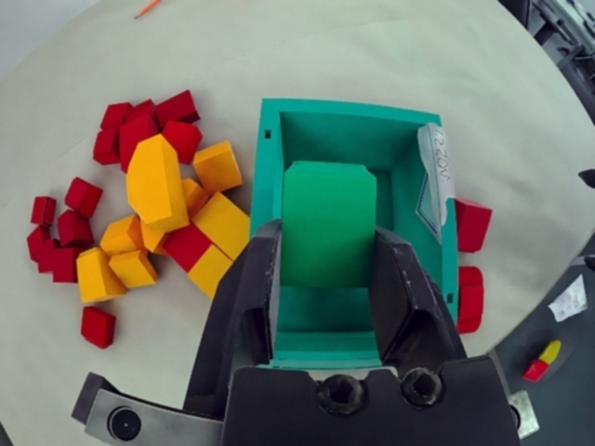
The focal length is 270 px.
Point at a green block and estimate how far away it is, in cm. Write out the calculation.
Position in the image: (328, 195)
Endpoints: (326, 286), (331, 162)
Size in the image = sqrt((331 - 326)**2 + (286 - 162)**2) = 124 px
Real size ~ 4.2 cm
Depth = focal length * real size / size in the image = 270 * 4.2 / 124 = 9.1 cm
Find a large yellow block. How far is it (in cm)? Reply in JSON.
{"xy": [157, 172], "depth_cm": 16.3}
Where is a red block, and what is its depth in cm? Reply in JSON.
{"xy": [92, 327], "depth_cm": 18.5}
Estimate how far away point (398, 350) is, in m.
0.066
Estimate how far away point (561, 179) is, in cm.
23.8
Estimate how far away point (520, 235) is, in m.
0.222
